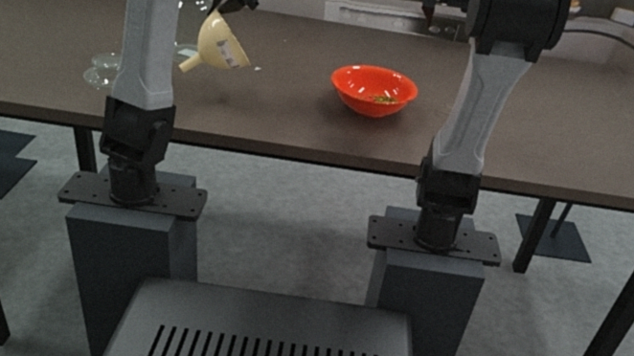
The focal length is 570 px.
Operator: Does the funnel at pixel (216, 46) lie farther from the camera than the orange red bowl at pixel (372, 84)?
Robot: no
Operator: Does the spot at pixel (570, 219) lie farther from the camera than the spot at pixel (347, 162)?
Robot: yes
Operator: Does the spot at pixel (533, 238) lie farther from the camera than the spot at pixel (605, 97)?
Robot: yes
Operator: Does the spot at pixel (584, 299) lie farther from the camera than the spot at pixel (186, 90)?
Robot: yes
